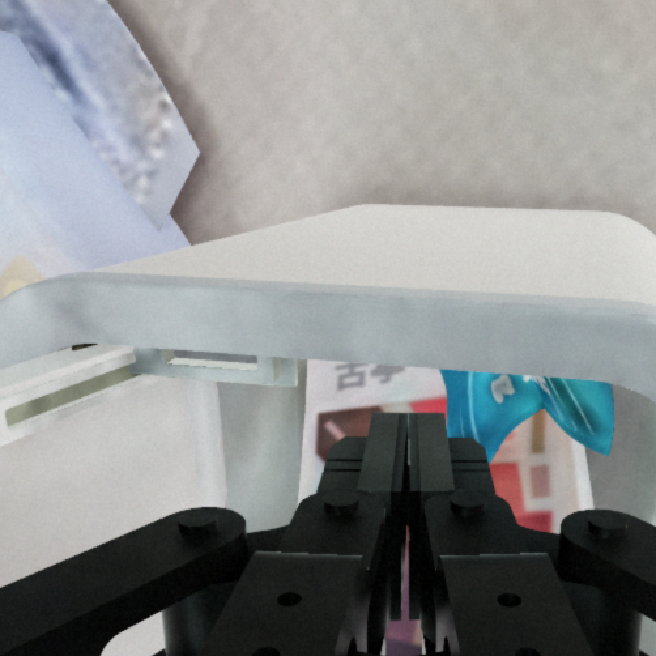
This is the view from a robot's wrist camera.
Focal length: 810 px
Input: When you look at this photo, can you tell me which of the two, the surface at x=472, y=596 or the surface at x=89, y=303, is positioned farther away from the camera that took it?
Output: The surface at x=89, y=303
Input: Camera distance of the surface at x=268, y=349 (inches)? A rough figure will do.
Output: 5 in
Input: Is the surface at x=333, y=328 nearer than 2 in to the camera or not? Write 1 for yes and 0 for no.
Output: 0
Input: Tell me how far into the scene the surface at x=213, y=371 sits, measured from the camera. Give it in inches. A rough figure will do.
Output: 6 in
Input: Find how much deeper the surface at x=201, y=405 is than the surface at x=293, y=614 in this image. Give it in inches. A rough figure will do.
Output: 4 in
Input: How far off is the surface at x=201, y=405 from the surface at x=472, y=596 (inches)? A rough figure will do.
Output: 4 in
